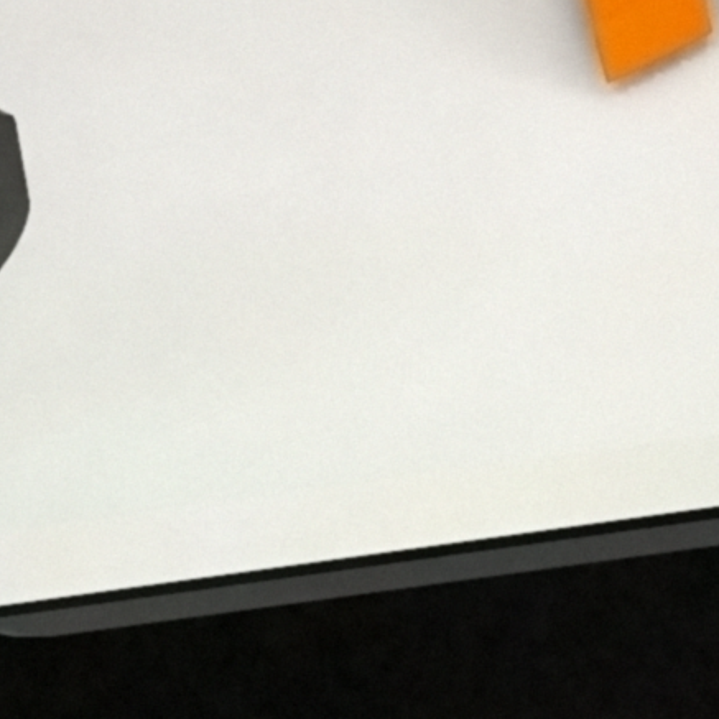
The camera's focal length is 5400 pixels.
1. I need the actual distance from the spot at pixel (668, 624) to the spot at pixel (354, 245), not the on-screen one.
1: 0.76 metres 2: 0.48 metres 3: 1.21 metres 4: 1.92 metres
1: 0.76 metres
2. Say which is nearer to the lens: the spot at pixel (520, 677) or the spot at pixel (50, 385).
1: the spot at pixel (50, 385) 2: the spot at pixel (520, 677)
1: the spot at pixel (50, 385)
3. Which one is less deep in the scene, the spot at pixel (354, 245) or the spot at pixel (575, 711)?
1: the spot at pixel (575, 711) 2: the spot at pixel (354, 245)
2: the spot at pixel (354, 245)
4. How do the spot at pixel (668, 624) and the spot at pixel (148, 292) compare, which is closer to the camera?
1: the spot at pixel (668, 624) 2: the spot at pixel (148, 292)
2: the spot at pixel (148, 292)
5. What's the length of the vector from the spot at pixel (575, 711) to the spot at pixel (571, 603), in metres?
0.03 metres
6. What's the distance to the spot at pixel (571, 603) from the camera position?
1: 1.34 metres 2: 2.53 metres
1: 1.34 metres
7. I'd like to know the distance between the spot at pixel (50, 385) and the spot at pixel (520, 677).
1: 0.48 metres 2: 0.76 metres
2: 0.76 metres
